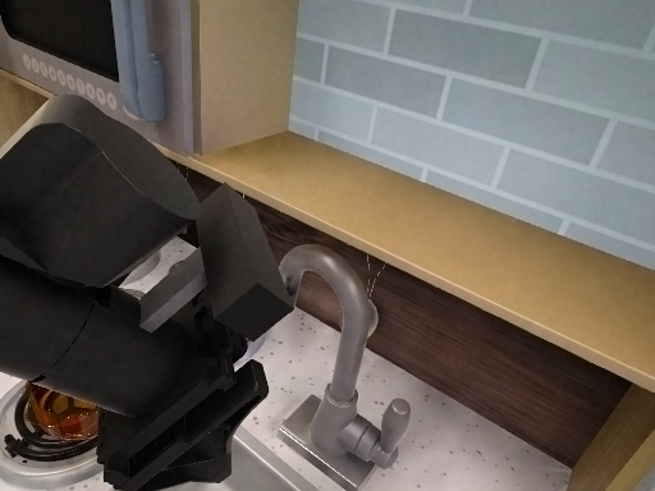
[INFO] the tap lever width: 2.1 centimetres.
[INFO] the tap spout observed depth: 35.0 centimetres.
